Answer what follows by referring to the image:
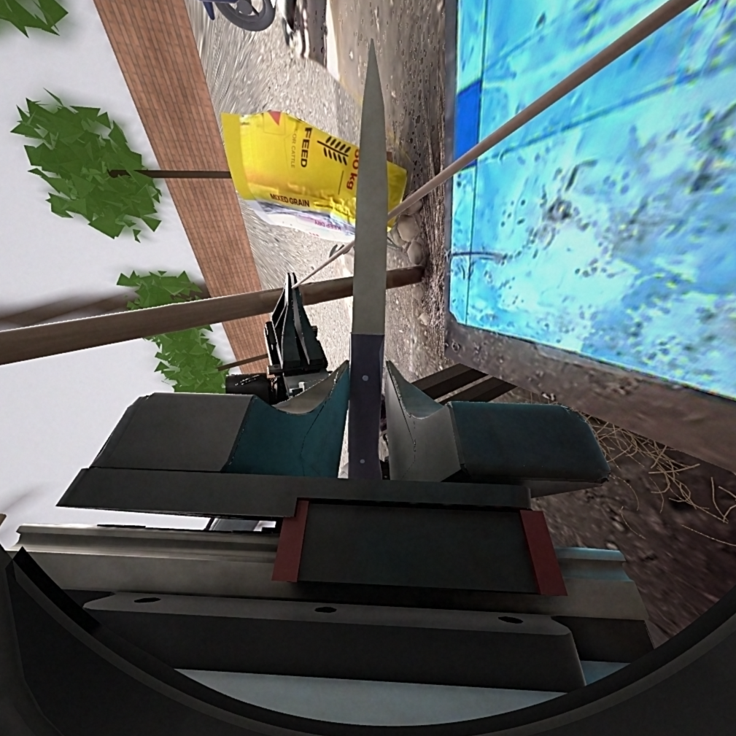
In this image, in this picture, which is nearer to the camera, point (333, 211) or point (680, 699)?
point (680, 699)

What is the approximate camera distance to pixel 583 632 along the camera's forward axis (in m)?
0.03

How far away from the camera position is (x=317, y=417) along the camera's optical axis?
3.01 inches

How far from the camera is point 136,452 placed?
1.32 inches

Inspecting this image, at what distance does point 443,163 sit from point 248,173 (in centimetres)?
62.5

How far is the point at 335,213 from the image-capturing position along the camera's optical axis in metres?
0.92

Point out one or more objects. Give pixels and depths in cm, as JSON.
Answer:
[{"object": "wooden pole", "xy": [171, 322], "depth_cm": 63.1}, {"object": "long thin stick", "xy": [593, 66], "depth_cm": 5.6}, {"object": "knife", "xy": [373, 198], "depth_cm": 12.5}, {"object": "feed sack", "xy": [319, 165], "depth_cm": 85.2}]

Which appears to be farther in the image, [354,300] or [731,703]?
[354,300]

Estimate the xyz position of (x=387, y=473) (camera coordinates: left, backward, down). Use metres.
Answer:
(-0.036, -0.438, 0.190)

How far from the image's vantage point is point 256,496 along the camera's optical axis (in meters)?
0.03

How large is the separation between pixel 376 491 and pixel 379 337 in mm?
112

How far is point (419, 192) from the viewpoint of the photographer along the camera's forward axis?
0.11 m

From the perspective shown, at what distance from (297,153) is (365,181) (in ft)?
3.16

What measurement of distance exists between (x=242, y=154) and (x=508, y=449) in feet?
3.62

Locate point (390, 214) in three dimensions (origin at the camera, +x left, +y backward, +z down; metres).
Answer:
(-0.012, -0.126, -0.077)

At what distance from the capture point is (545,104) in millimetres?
65

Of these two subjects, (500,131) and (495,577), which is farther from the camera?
(500,131)

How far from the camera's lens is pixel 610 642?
2.7 centimetres
